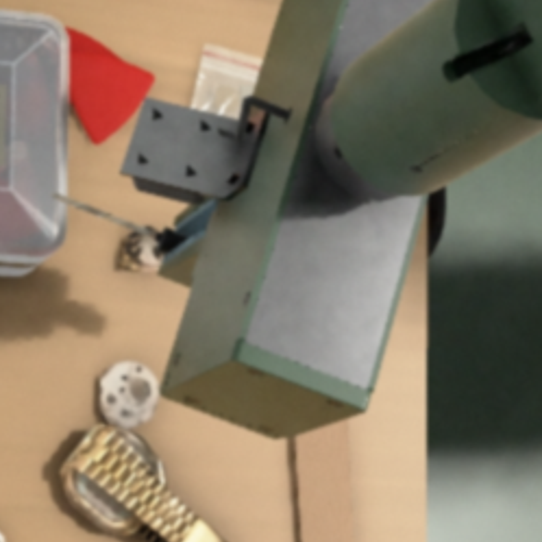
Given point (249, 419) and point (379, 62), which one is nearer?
point (379, 62)

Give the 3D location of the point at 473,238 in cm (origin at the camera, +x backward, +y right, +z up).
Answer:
(-151.0, 15.8, 2.6)

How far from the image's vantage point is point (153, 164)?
23.93 inches

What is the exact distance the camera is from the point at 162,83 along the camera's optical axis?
78.6 cm

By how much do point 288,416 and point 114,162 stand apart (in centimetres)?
22.6

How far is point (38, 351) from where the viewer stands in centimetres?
74.5

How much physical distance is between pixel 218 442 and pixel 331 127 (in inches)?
9.76

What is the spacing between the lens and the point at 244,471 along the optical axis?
76.6cm

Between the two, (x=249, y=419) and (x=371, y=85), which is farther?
(x=249, y=419)

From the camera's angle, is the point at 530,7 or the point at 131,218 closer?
the point at 530,7

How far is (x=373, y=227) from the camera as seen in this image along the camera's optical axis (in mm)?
556

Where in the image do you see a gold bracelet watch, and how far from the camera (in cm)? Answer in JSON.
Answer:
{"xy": [125, 501], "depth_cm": 72.9}

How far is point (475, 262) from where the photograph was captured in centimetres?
150.6

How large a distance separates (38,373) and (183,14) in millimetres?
164

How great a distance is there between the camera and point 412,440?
2.608 feet

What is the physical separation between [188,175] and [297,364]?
3.62 inches

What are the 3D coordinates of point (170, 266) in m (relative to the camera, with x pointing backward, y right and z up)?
(-0.688, -0.036, 0.002)

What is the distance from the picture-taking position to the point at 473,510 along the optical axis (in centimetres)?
146.4
